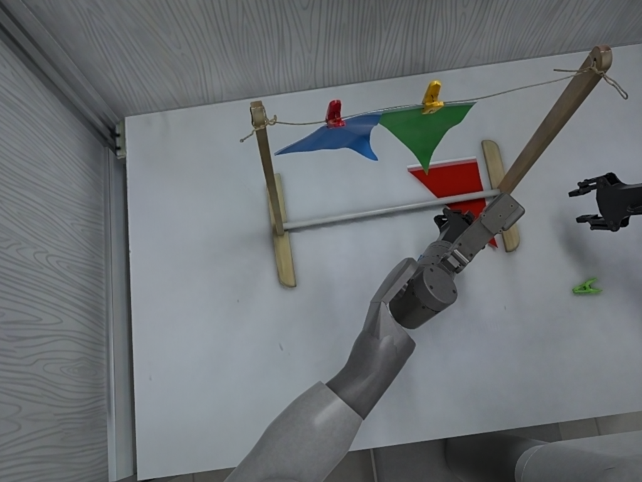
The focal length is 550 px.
<question>The green triangle flag at [420, 142] is how far from the camera?
1) 29.9 in
2) 17.3 in</question>
<answer>1</answer>
<question>Quick one: pixel [283, 101] nearer the lens than the yellow clip at [431, 96]?
1) Yes
2) No</question>
<answer>2</answer>
<question>When you look at this picture and think about how far things are from the camera, which would you say is nearer, the wooden stand at [592, 78] or pixel [202, 120]?
1) pixel [202, 120]
2) the wooden stand at [592, 78]</question>
<answer>2</answer>
<question>Can you tell me whether pixel [175, 115] or the blue triangle flag at [321, 138] is closer to the camera?
1) pixel [175, 115]
2) the blue triangle flag at [321, 138]</question>
<answer>2</answer>
<question>How far does the red clip at [330, 115] lie from the point of view of this shot?
1) 81.7 in
2) 44.3 in
3) 24.0 in
4) 150.8 in</question>
<answer>3</answer>
<question>Find which of pixel [209, 324] and pixel [451, 237] lies farther from the camera.
1) pixel [209, 324]
2) pixel [451, 237]</question>
<answer>1</answer>
